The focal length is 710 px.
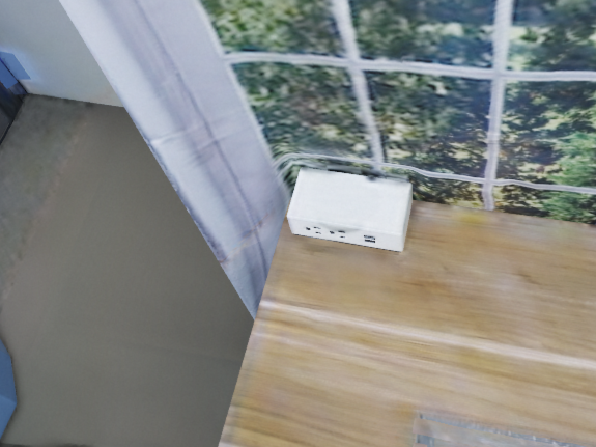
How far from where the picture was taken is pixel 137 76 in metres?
0.68

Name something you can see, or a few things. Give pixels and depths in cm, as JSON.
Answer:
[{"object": "white box", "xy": [325, 216], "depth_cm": 84.2}]

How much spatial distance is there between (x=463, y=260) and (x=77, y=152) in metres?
1.56

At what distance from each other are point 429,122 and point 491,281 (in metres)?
0.22

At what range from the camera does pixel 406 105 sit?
70.2 cm

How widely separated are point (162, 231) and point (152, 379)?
1.348ft

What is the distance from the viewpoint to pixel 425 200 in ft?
2.92

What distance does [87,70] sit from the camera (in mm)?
2053

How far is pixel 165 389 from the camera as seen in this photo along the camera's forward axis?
173.5 centimetres

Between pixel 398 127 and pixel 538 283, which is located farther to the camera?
pixel 538 283

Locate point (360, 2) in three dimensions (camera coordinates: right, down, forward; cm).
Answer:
(5.1, -18.1, 58.2)

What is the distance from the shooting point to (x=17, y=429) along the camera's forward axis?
1743mm

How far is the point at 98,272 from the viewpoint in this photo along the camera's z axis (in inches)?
75.55

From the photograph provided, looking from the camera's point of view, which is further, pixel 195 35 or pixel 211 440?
pixel 211 440

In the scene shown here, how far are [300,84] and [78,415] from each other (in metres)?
1.31

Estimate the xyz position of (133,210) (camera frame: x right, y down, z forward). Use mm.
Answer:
(-462, -38, 1998)

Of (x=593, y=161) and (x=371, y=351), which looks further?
(x=371, y=351)

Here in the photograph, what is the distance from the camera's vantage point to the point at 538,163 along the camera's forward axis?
2.448ft
